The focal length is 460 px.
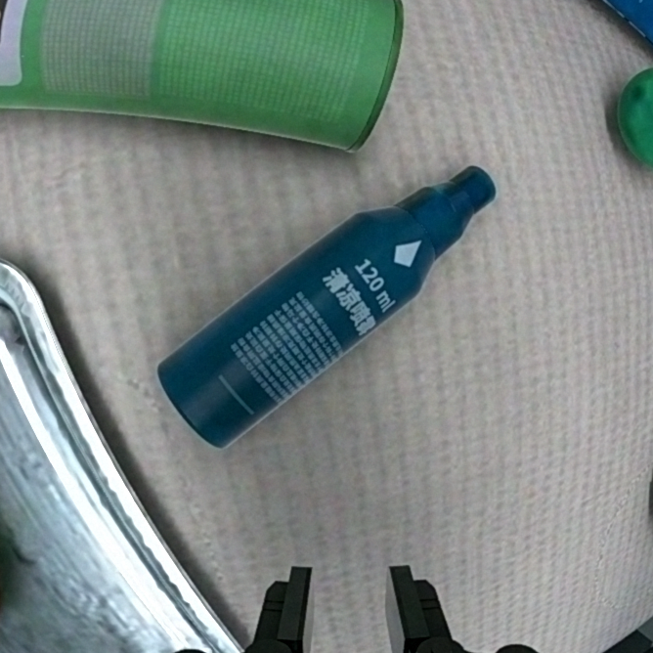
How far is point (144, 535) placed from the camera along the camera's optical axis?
0.577ft

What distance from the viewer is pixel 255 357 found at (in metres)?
0.16

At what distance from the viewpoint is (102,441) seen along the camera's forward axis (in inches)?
6.63

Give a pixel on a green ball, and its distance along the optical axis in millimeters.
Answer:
(650, 117), 189 millimeters

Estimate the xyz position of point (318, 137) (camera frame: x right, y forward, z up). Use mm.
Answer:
(-3, 158, 69)

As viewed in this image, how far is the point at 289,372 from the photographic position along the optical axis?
161 mm

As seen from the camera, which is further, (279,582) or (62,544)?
(62,544)

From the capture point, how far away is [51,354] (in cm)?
16.0

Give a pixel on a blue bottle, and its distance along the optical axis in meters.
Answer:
(221, 357), 0.155 meters

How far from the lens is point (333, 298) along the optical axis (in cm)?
15.9

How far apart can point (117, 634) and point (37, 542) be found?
0.225 feet

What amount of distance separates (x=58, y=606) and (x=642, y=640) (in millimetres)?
546

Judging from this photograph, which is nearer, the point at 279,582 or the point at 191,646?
the point at 279,582

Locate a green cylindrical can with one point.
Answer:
(234,19)

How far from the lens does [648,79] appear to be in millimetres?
186

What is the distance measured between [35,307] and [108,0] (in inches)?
4.53

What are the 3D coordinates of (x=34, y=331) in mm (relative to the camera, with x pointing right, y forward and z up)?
(-115, 157, -2)

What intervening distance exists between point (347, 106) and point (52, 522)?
22.0 centimetres

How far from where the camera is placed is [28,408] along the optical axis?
0.17 m

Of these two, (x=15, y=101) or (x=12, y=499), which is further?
(x=12, y=499)
